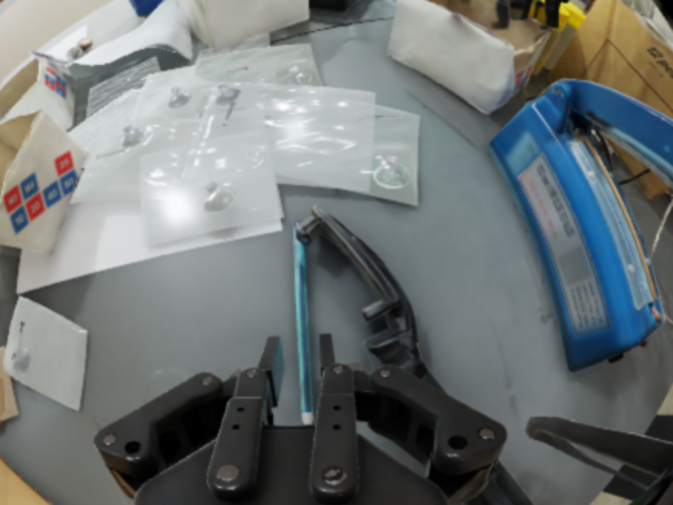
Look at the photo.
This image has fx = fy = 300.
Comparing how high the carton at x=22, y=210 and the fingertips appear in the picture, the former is higher.
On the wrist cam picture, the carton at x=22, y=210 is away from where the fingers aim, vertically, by 93 mm up.
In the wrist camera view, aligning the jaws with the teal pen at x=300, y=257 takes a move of 3 mm to the left and 42 mm up.
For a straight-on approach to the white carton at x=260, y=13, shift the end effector 59 mm to the left and 326 mm up.
